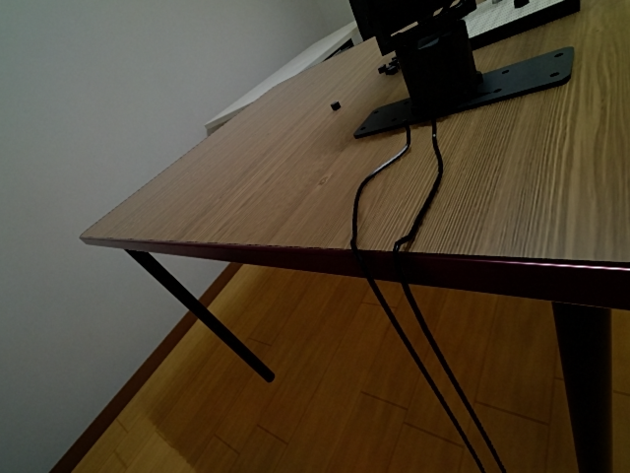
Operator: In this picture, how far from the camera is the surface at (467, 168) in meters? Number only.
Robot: 0.22
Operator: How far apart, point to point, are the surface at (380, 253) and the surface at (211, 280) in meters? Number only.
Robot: 1.70
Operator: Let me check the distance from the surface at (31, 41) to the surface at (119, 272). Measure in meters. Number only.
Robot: 0.95
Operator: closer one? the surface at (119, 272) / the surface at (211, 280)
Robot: surface at (119, 272)
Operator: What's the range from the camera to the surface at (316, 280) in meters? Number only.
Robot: 1.46
